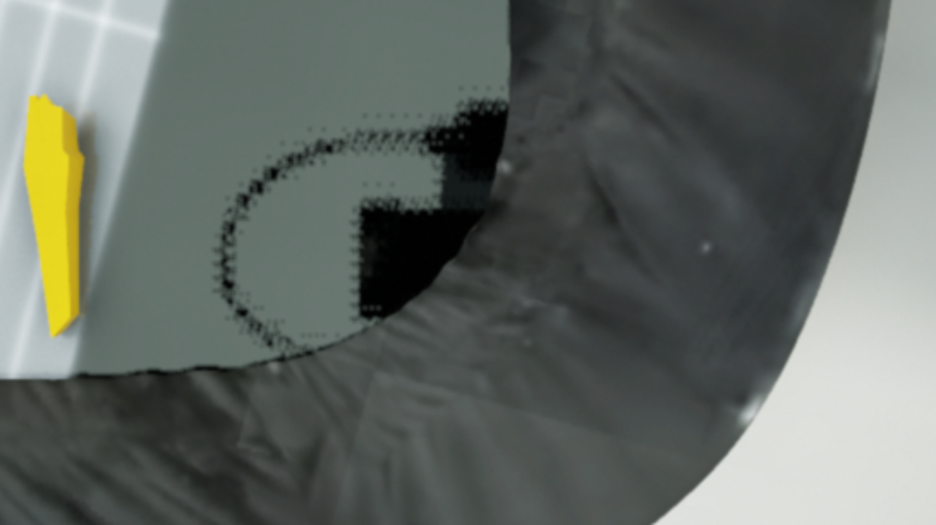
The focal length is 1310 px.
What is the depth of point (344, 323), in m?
0.379
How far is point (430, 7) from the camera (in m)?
0.370
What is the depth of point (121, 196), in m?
0.376
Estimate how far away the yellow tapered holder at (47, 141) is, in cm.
37.0
